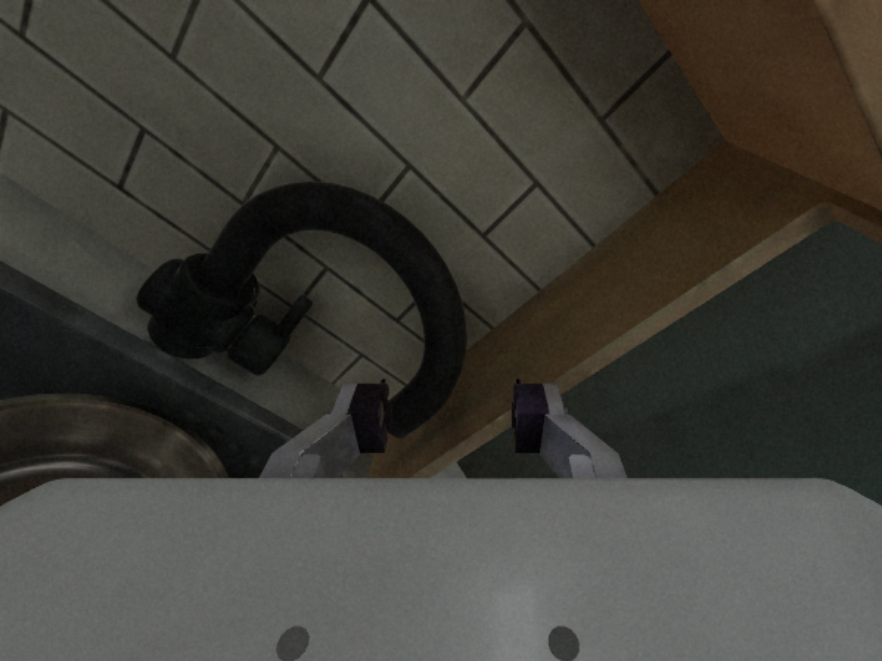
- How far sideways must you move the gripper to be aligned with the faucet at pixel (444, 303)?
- Left by 4 millimetres
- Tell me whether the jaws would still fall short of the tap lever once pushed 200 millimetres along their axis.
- Nope
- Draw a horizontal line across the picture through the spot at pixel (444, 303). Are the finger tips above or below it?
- Below
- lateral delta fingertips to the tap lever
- Left by 100 millimetres
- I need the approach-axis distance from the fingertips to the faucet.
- Around 46 millimetres
